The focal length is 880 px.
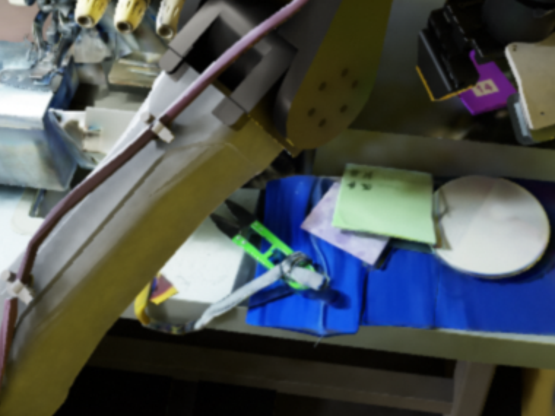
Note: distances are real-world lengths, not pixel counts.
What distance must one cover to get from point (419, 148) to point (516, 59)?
131mm

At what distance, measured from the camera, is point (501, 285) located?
2.170 feet

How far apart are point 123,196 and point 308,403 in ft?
3.384

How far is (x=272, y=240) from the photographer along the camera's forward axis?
686 mm

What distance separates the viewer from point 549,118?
25.63 inches

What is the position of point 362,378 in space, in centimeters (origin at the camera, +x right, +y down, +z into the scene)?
(12.7, 25.1, 130.3)

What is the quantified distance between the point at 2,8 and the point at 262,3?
14.64 inches

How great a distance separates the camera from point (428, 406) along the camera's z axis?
4.242 feet

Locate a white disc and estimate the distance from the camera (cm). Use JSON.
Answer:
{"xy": [498, 228], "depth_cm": 68.3}

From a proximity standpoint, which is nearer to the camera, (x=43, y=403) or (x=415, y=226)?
(x=43, y=403)

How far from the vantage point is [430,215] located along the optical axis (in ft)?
2.257

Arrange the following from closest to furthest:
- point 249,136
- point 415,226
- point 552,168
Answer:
point 249,136, point 415,226, point 552,168

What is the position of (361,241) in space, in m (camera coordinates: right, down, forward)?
(0.066, 0.026, 0.681)

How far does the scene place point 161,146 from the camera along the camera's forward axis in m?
0.439

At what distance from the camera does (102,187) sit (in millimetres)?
446

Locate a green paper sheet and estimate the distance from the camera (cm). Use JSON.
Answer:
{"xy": [360, 200], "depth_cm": 69.6}

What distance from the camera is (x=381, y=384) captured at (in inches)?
51.01

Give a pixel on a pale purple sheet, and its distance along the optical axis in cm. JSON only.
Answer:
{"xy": [348, 241], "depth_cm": 68.2}

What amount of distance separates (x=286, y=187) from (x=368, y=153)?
0.084 m
